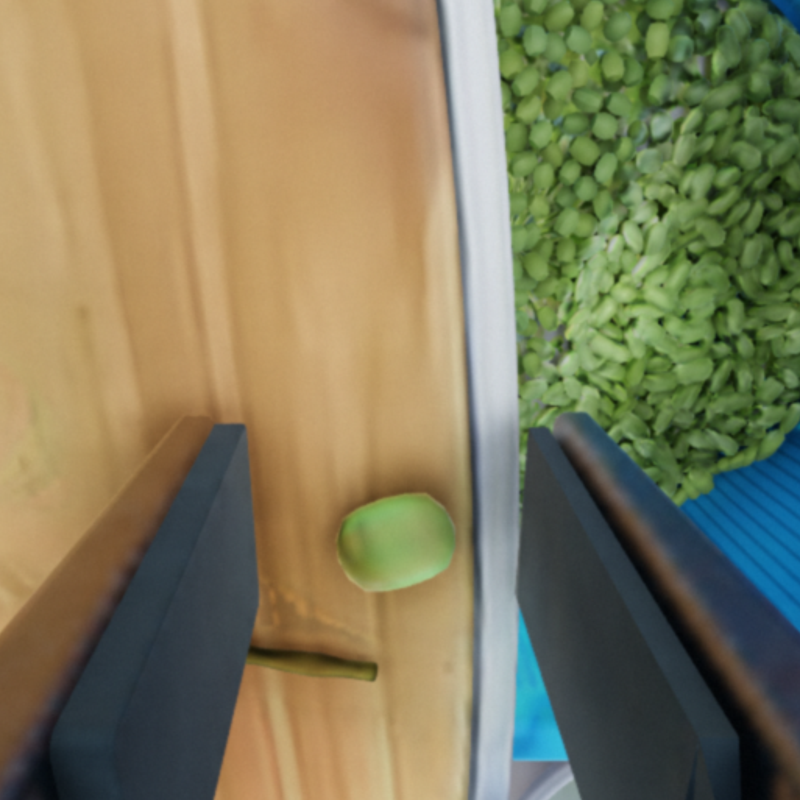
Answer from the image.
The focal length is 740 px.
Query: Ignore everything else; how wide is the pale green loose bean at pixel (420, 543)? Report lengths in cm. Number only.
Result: 1.3
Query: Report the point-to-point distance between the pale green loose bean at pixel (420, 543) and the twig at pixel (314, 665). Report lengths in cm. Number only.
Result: 2.3
